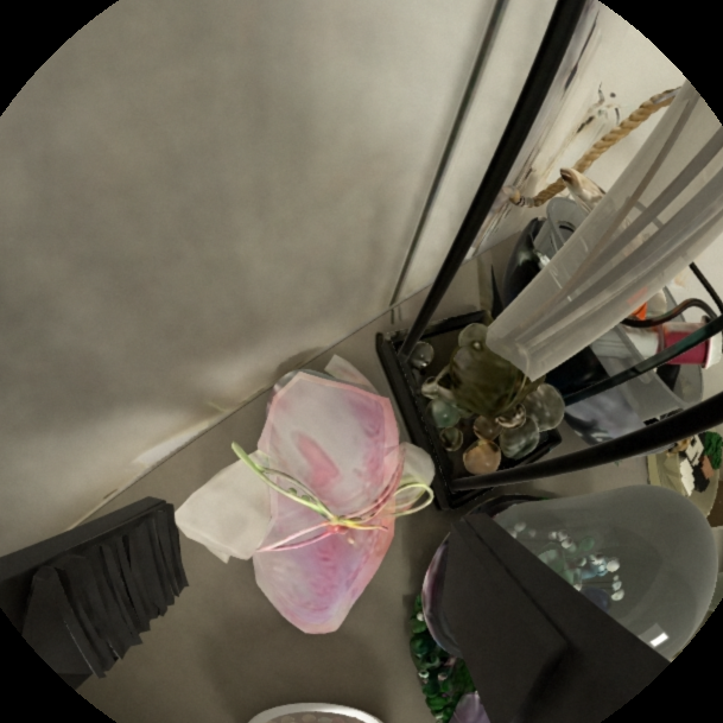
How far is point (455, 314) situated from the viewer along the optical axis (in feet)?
0.66

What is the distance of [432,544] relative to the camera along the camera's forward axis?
13.3cm

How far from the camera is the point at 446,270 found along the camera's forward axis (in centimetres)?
10.1

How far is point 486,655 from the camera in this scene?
0.03 m

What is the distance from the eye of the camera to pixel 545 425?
14.1 centimetres

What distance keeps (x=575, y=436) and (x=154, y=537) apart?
236 millimetres

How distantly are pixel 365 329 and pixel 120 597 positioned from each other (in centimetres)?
17.3

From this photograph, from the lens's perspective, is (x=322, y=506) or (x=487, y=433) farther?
(x=487, y=433)

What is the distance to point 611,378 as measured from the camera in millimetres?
116

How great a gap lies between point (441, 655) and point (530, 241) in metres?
0.26

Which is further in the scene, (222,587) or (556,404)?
(556,404)

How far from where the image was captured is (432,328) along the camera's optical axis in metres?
0.18

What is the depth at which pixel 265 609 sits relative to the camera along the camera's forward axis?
106mm

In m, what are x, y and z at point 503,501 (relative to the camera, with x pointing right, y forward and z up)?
(0.069, 0.122, -0.067)

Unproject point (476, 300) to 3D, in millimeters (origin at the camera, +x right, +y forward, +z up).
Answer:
(86, 209, 45)

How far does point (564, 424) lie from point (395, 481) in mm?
141
